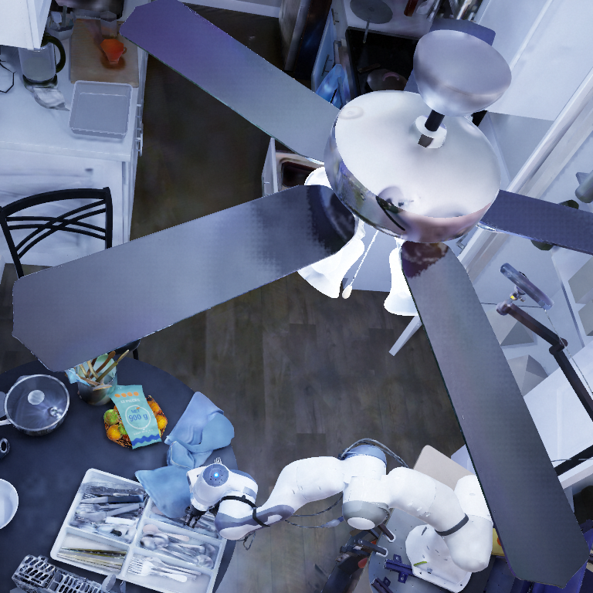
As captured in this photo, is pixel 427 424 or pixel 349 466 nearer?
pixel 349 466

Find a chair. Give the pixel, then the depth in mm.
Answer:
(24, 202), 2516 mm

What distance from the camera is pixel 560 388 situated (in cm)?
237.4

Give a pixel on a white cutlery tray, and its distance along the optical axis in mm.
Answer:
(137, 550), 1982 mm

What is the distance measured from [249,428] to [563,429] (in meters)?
1.451

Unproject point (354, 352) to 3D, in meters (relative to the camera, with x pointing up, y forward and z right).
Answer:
(-0.305, 3.461, 0.318)

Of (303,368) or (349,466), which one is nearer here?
(349,466)

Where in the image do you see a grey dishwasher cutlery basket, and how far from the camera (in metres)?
(45, 566), 1.856 metres

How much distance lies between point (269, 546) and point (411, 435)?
3.038 ft

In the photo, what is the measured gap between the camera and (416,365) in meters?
3.502

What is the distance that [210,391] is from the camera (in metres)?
3.154

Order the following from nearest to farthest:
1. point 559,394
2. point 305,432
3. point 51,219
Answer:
point 559,394 → point 51,219 → point 305,432

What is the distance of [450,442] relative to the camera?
3.290m

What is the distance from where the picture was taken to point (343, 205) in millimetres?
1053

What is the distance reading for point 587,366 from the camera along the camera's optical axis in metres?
2.230

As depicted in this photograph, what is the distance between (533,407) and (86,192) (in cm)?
200.4

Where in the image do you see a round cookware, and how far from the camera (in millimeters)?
(32, 411), 2074 millimeters

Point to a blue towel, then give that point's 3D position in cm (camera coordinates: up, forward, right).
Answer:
(181, 439), at (-50.3, 223.0, -40.3)

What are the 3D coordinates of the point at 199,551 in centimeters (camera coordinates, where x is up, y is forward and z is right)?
(-81.9, 203.9, -31.1)

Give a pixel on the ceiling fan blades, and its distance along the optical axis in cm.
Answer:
(115, 289), 89.1 cm

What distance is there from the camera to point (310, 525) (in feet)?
9.514

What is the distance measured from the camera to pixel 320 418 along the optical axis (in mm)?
3203

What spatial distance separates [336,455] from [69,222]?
1644 millimetres
